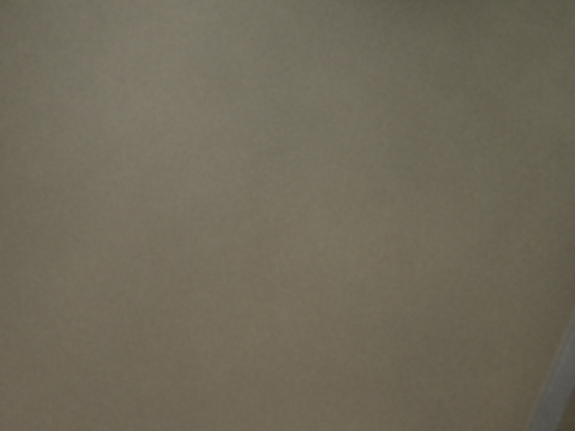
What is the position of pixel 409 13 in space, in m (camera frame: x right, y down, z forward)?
(0.233, -0.373, 1.059)

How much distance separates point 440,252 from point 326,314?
0.232 metres

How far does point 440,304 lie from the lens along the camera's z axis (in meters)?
1.054

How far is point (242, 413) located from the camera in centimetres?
111.8

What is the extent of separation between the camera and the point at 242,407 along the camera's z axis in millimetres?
1118

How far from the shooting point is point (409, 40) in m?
1.060

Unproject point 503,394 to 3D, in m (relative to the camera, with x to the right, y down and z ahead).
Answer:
(0.405, 0.333, 1.035)

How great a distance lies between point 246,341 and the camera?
3.661 feet

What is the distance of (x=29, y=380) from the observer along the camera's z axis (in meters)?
1.180

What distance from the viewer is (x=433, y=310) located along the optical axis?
1057mm

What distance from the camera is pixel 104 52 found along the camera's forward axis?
3.788ft

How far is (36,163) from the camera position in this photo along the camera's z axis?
1.175 m

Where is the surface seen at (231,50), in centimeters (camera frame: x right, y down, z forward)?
(-7.8, -29.6, 111.6)
